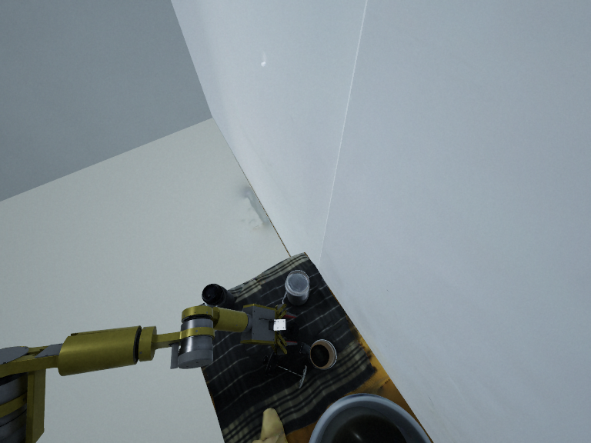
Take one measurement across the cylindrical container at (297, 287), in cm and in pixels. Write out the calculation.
Real size ≈ 7.5 cm
Endpoints: (285, 286), (309, 289)
Size in pixels = √((309 - 285)² + (289 - 286)²) = 24 px
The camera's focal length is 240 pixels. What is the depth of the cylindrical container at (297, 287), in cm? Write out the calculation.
Depth = focal length × real size / size in pixels = 240 × 7.5 / 24 = 75.0 cm
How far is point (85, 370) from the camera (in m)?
0.400
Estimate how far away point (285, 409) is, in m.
0.700
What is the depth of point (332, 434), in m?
0.637
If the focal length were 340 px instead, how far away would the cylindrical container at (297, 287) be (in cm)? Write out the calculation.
Depth = focal length × real size / size in pixels = 340 × 7.5 / 24 = 106.2 cm
